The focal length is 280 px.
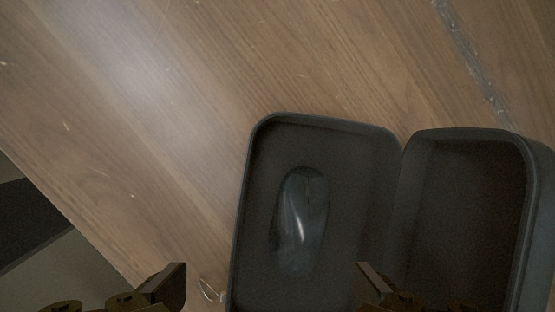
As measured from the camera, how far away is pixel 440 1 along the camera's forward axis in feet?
1.061

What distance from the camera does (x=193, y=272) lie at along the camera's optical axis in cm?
31.3

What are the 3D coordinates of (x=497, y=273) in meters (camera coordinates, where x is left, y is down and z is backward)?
(-0.134, 0.072, -0.171)

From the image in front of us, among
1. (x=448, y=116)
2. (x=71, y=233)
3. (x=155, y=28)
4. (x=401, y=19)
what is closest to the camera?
(x=155, y=28)

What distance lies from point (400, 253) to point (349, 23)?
0.827 ft

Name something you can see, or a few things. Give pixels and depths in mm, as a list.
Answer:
- black computer mouse [295,200]: 287 mm

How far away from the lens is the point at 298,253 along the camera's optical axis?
280 millimetres

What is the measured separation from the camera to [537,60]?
0.352 meters

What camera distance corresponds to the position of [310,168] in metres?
0.310

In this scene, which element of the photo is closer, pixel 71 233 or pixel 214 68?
pixel 214 68

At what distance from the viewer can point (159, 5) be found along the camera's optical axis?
0.911 ft

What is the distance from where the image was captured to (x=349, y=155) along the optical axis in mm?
323

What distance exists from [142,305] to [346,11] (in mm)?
322

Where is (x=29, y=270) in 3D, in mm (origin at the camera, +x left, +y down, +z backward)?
(969, 448, -1094)

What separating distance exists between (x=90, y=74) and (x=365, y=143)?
0.974 ft

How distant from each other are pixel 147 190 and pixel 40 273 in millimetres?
1209

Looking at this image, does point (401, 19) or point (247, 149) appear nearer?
point (247, 149)

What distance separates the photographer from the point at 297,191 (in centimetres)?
29.1
